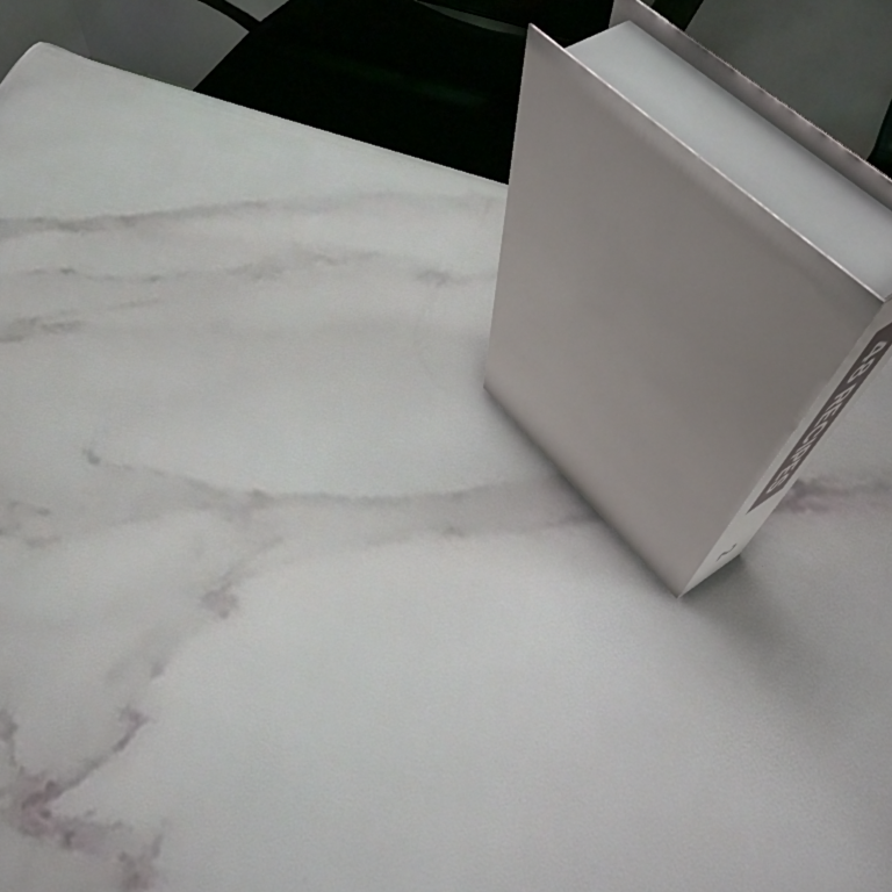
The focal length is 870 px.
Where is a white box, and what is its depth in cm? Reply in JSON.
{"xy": [683, 186], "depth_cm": 27.7}
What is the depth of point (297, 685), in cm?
39.4
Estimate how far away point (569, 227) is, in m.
0.34
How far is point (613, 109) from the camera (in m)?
0.29
